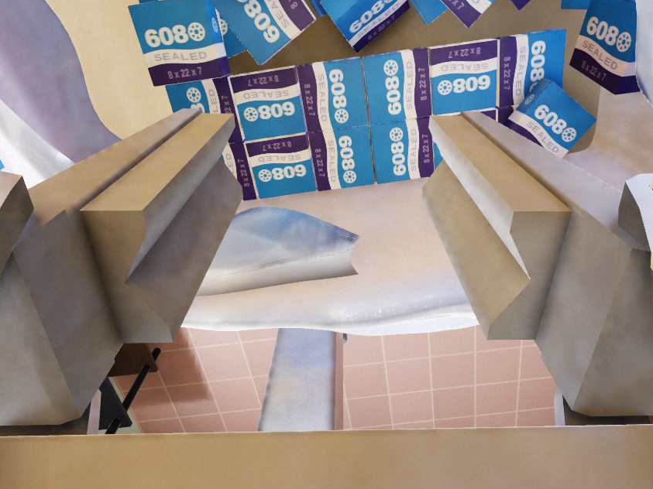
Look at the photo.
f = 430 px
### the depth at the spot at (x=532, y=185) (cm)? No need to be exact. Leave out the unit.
6

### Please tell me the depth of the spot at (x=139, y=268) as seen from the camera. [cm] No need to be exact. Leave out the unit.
6

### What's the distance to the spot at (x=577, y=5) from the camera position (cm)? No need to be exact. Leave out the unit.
21

